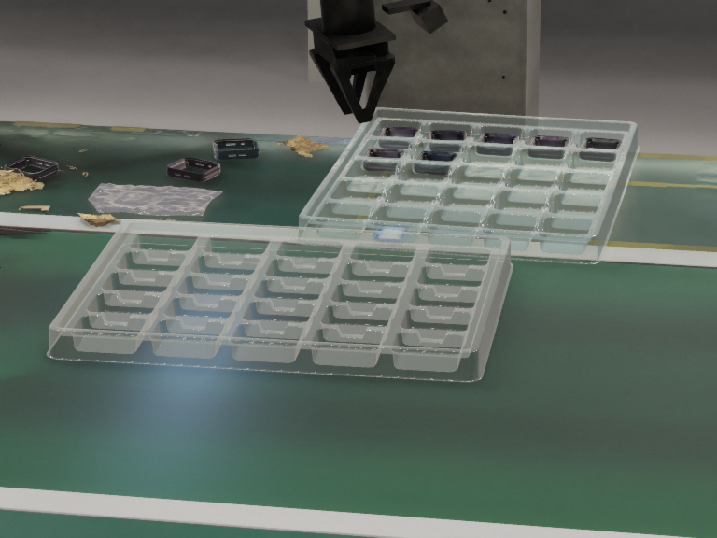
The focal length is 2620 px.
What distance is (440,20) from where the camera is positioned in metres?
2.771

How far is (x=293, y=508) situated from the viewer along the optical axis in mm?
2054

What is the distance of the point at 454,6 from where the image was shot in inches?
115.87

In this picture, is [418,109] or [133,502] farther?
[418,109]

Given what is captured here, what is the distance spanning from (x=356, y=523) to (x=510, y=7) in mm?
1042

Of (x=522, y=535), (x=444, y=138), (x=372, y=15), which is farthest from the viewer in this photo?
(x=444, y=138)

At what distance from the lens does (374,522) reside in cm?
203.0

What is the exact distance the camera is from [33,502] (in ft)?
6.776

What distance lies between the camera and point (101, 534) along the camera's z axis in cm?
201.6

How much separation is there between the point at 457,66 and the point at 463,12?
0.209 ft

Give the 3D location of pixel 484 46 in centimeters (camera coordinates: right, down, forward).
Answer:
(14.2, -25.1, 295.3)

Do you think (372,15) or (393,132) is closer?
(372,15)

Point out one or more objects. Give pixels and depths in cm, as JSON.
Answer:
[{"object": "clear tray", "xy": [312, 316], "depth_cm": 239.0}, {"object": "clear bag", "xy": [116, 199], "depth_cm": 274.9}]

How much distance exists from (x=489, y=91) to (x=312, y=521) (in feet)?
3.399

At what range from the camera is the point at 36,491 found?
82.07 inches

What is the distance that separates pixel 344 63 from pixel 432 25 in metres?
0.112

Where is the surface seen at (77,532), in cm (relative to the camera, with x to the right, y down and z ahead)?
(-21.7, 20.3, 201.9)

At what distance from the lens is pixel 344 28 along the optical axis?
8.960ft
